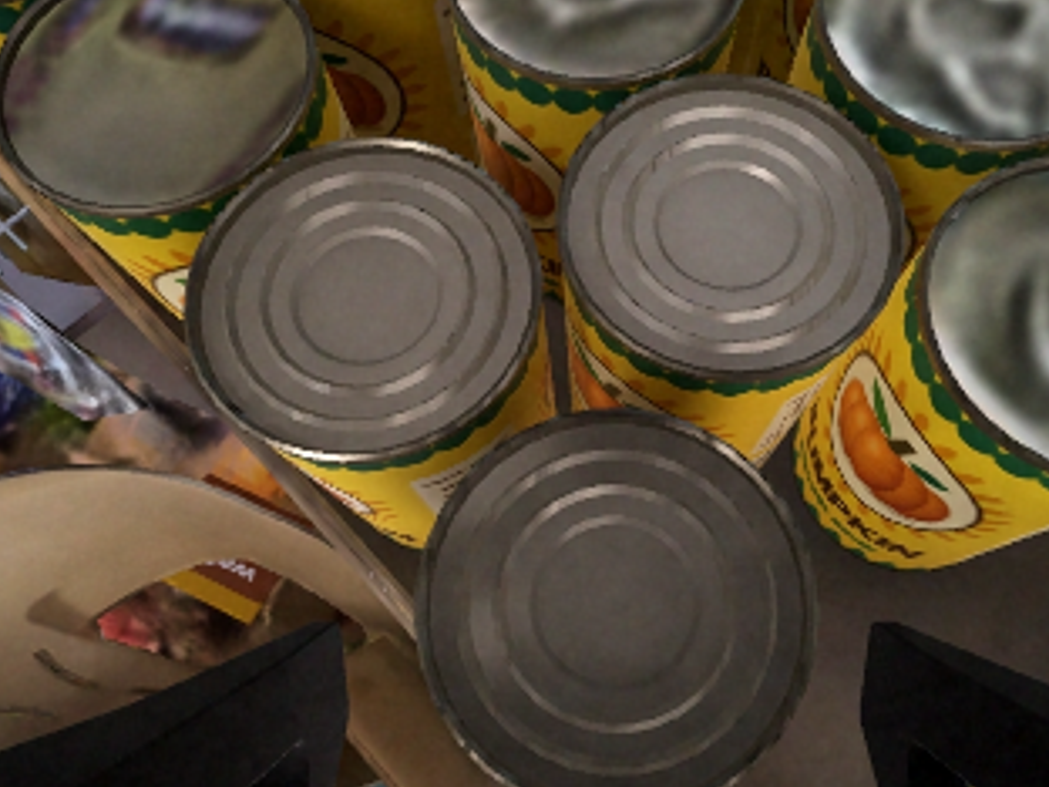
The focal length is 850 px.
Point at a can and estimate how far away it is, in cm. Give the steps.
Pixel: (576, 617)
Opposite edges: (414, 613), (819, 613)
Size in pixels = 819 - 414 = 405 px
True size: about 5.4 cm
Distance = focal length * true size / size in pixels = 850 * 5.4 / 405 = 11.3 cm
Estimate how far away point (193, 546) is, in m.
0.535
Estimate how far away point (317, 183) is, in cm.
13.7
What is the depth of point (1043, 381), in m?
0.126
